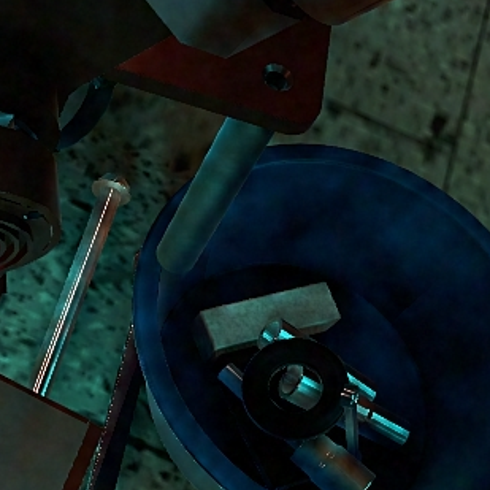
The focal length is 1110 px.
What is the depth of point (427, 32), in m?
0.840
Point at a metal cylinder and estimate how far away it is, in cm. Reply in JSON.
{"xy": [379, 422], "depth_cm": 64.6}
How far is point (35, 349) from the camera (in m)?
0.650
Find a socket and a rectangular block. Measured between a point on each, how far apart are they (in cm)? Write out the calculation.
Socket: at (336, 468), depth ≈ 60.8 cm
Rectangular block: at (252, 317), depth ≈ 65.9 cm
Offset in the image plane ≈ 9.3 cm
Depth offset = 65.9 - 60.8 = 5.1 cm
Distance = √(offset in the image plane² + depth offset²) = √(9.3² + 5.1²) = 10.6 cm
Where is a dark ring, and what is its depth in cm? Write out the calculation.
Pixel: (298, 354)
Edges: (294, 337), (294, 440)
Size in pixels = 440 - 337 = 103 px
True size ≈ 6.0 cm
Distance = focal length · true size / size in pixels = 1110 · 6.0 / 103 = 64.7 cm
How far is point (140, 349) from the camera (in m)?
0.560
